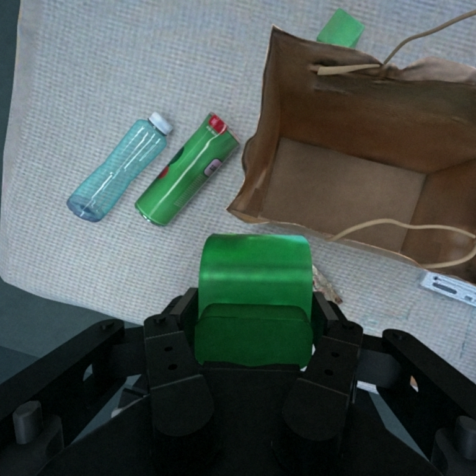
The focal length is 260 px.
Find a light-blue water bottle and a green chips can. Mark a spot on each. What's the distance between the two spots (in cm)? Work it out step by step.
Light-blue water bottle: pixel (114, 183), depth ≈ 44.8 cm
Green chips can: pixel (154, 202), depth ≈ 43.2 cm
Difference across the image ≈ 8.3 cm
Depth difference = 44.8 − 43.2 = 1.6 cm
Total distance = √(difference across the image² + depth difference²) = √(8.3² + 1.6²) = 8.5 cm
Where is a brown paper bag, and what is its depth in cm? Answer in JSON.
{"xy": [465, 180], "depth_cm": 36.5}
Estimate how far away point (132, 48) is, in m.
0.46
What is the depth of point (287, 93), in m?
0.30
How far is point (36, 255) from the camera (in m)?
0.53
